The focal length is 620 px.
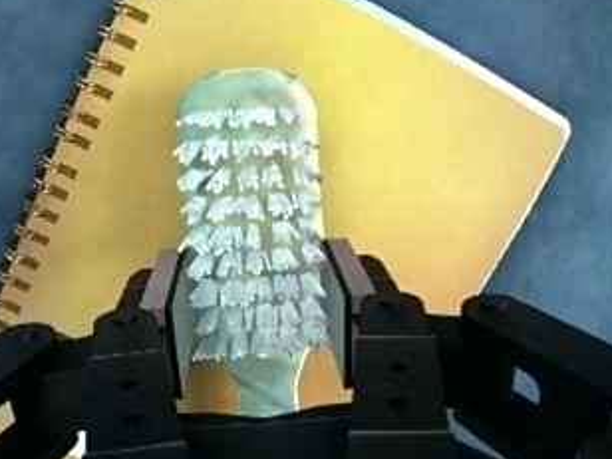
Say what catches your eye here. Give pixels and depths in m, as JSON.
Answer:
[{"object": "green long handled brush", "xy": [243, 253], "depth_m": 0.156}]

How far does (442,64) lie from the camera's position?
0.188 metres

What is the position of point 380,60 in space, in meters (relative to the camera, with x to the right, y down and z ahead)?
(0.023, -0.051, 0.185)

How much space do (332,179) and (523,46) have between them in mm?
80

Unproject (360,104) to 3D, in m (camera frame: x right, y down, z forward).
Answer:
(0.017, -0.038, 0.189)

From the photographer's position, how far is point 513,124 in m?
0.199

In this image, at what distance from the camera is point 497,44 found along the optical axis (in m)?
0.196

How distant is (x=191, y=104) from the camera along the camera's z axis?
0.471 feet

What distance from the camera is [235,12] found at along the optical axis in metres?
0.174

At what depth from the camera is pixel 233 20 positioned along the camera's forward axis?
0.175 metres

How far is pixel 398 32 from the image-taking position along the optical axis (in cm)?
18.3

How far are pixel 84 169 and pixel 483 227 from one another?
13.3 cm

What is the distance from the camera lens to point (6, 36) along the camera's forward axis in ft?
0.575

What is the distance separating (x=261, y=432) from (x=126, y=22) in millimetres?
132
